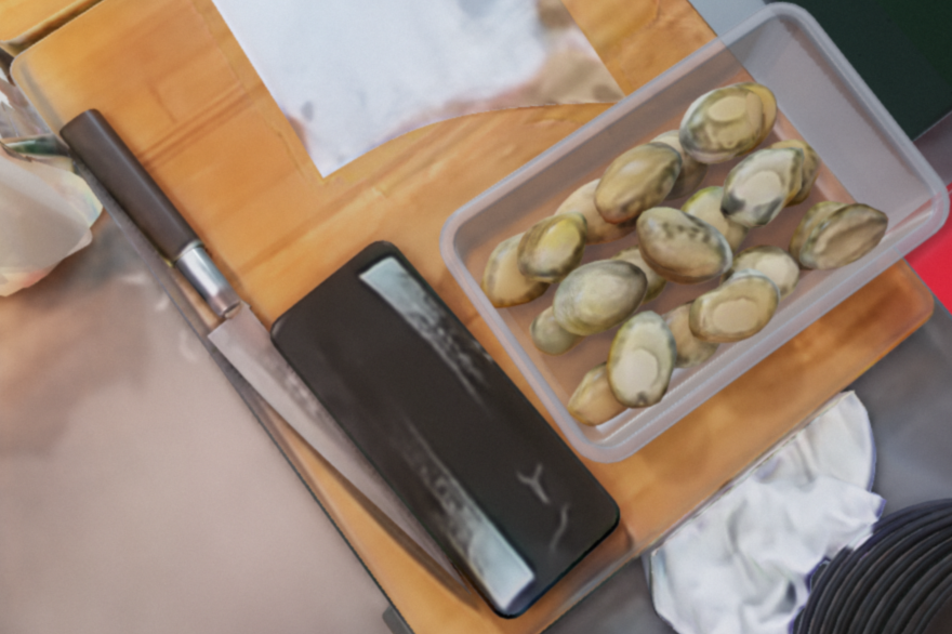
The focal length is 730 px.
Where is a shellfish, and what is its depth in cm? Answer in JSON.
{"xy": [689, 247], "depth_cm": 42.5}
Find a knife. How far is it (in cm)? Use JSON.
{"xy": [129, 182], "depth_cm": 44.9}
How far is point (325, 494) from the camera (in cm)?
44.2
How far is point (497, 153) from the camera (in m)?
0.475
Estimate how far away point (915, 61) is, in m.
1.191
